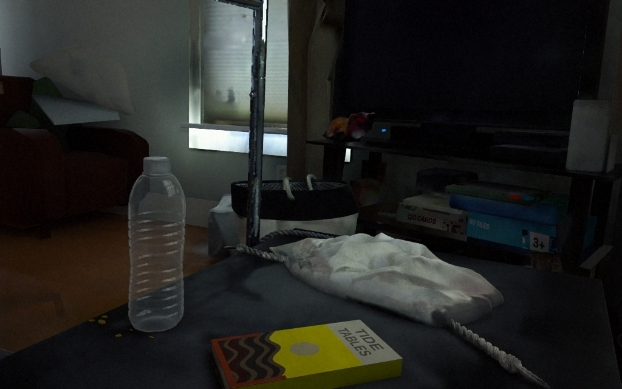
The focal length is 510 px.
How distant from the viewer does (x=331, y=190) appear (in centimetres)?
170.0

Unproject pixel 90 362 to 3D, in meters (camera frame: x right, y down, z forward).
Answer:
(-0.218, 0.167, 0.510)

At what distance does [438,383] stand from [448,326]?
0.412 ft

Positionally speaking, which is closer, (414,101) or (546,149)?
(546,149)

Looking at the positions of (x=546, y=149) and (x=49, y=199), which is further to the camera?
(x=49, y=199)

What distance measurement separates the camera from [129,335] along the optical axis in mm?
569

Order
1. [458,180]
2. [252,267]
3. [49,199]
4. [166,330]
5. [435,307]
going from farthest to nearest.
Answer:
1. [49,199]
2. [458,180]
3. [252,267]
4. [435,307]
5. [166,330]

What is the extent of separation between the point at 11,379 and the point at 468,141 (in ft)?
5.298

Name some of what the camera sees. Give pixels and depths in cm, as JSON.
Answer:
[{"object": "white drawstring bag", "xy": [397, 287], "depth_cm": 66.3}, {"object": "water bottle", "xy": [158, 279], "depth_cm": 56.5}, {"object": "cord", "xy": [514, 366], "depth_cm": 52.0}, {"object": "clothes rack", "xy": [261, 36], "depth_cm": 85.5}]

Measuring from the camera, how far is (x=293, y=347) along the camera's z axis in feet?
1.699

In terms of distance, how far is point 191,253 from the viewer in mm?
2314

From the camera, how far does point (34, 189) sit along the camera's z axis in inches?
90.08

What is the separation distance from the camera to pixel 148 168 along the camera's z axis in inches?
21.80

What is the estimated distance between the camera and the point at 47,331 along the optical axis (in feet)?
5.012

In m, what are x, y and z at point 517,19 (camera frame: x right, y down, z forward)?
(0.654, -0.552, 1.624)

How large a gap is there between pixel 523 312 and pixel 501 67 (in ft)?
3.929

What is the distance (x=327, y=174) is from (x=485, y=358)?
4.917ft

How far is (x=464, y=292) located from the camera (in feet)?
2.251
